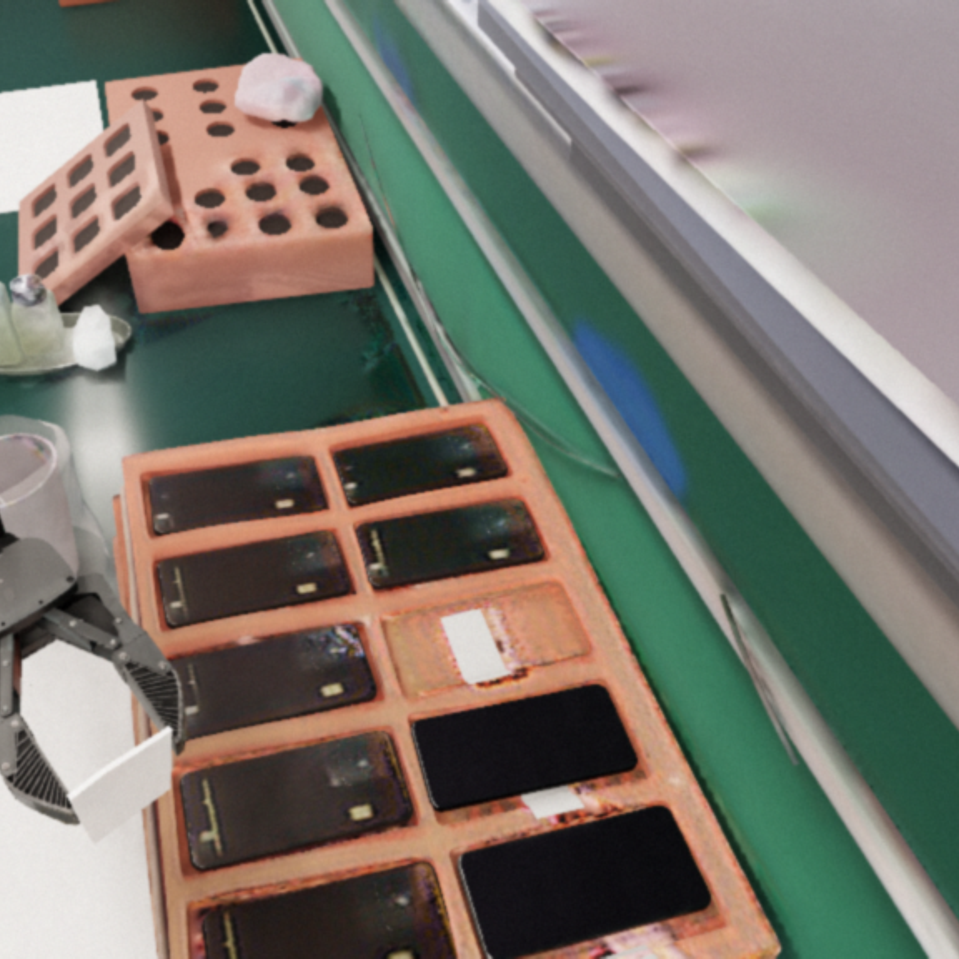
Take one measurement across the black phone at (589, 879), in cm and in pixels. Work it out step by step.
Physical size ≈ 16.1 cm
Opposite edges: (469, 911), (690, 853)
Apparent size = √((690 - 469)² + (911 - 853)²) = 228 px
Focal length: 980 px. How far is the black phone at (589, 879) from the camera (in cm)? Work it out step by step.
Distance from the camera = focal length × physical size / apparent size = 980 × 16.1 / 228 = 69.2 cm
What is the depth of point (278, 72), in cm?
154.2
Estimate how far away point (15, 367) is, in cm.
123.6
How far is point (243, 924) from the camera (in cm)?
64.2
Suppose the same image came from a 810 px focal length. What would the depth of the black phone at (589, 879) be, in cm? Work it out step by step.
Distance from the camera = focal length × physical size / apparent size = 810 × 16.1 / 228 = 57.2 cm
